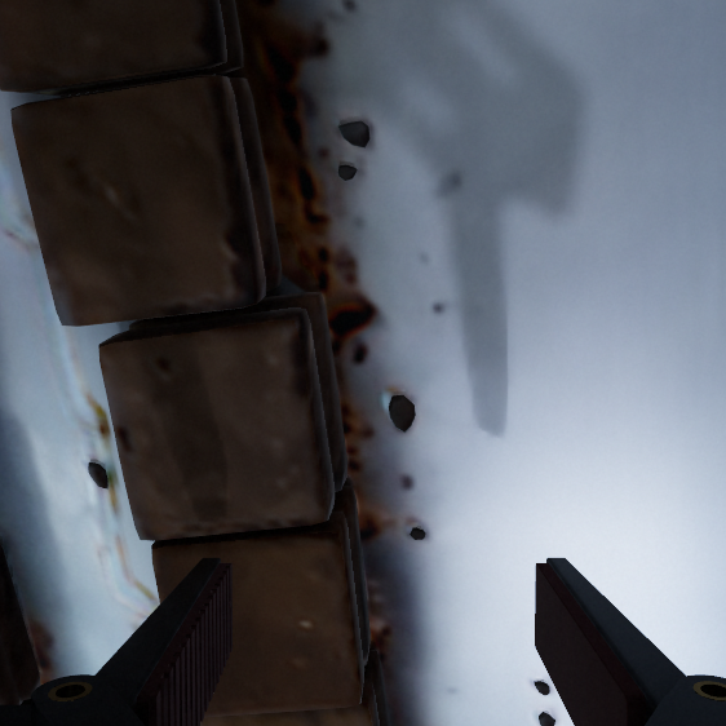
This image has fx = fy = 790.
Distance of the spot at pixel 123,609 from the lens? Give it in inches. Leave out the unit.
10.6
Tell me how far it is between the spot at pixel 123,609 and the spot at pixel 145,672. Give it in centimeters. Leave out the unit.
14.7
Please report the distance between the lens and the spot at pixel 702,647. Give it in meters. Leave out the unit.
0.249
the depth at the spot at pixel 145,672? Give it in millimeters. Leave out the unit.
132
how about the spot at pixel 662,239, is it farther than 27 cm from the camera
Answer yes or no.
No
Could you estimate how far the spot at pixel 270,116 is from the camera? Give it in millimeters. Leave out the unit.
217
